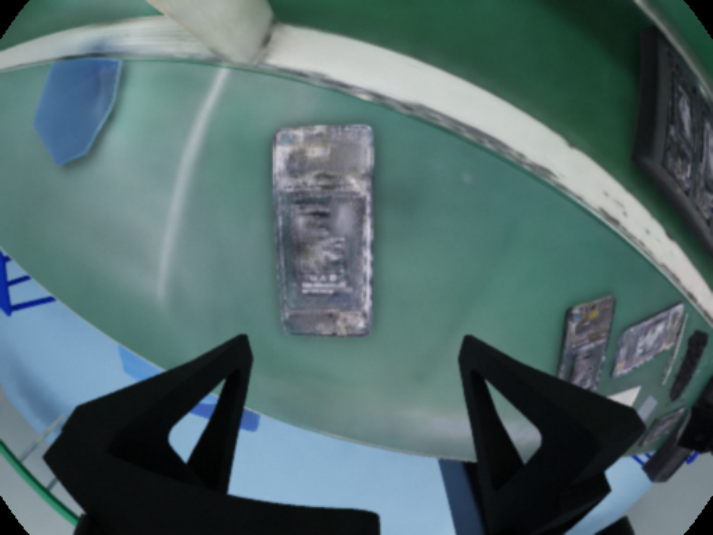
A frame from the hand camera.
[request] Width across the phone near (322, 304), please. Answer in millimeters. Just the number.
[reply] 74
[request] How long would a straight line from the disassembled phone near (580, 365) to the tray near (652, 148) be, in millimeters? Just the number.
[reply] 248
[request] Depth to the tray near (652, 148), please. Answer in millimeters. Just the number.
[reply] 169
